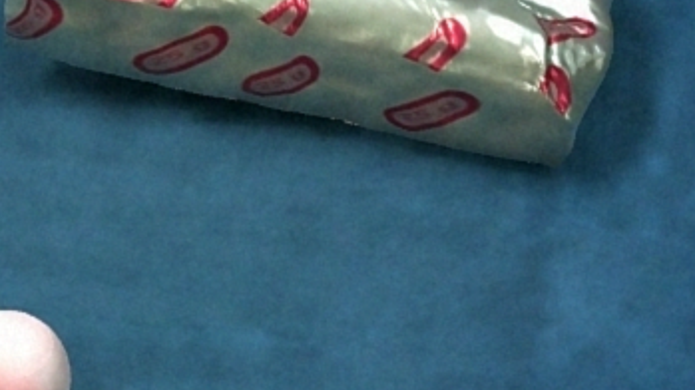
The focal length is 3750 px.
Looking at this photo, what's the depth of the surface at (x=385, y=299)?
[1] 129.3 centimeters
[2] 89.9 centimeters
[3] 267.3 centimeters
[4] 185.9 centimeters
=> [2]
What's the depth of the surface at (x=253, y=345) in this frame?
[1] 88.5 centimeters
[2] 45.5 centimeters
=> [1]
is the camera less than 60 centimeters away from the surface at (x=335, y=94)
[1] Yes
[2] No
=> [2]
How far does the camera sit from the surface at (x=285, y=303)?
[1] 167.0 centimeters
[2] 89.6 centimeters
[3] 48.1 centimeters
[4] 311.1 centimeters
=> [2]
